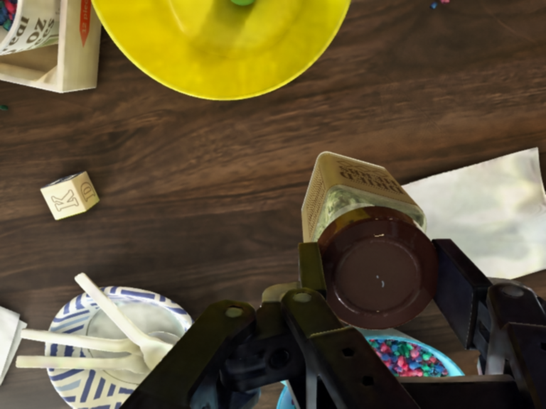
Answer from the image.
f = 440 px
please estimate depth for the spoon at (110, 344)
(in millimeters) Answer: 411
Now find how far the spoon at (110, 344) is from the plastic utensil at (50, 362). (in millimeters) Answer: 55
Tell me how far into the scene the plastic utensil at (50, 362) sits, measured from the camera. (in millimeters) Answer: 405
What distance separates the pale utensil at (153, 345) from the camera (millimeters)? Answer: 424
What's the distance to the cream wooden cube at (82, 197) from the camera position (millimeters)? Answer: 373
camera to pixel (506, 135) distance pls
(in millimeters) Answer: 377
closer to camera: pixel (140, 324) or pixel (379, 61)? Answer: pixel (379, 61)
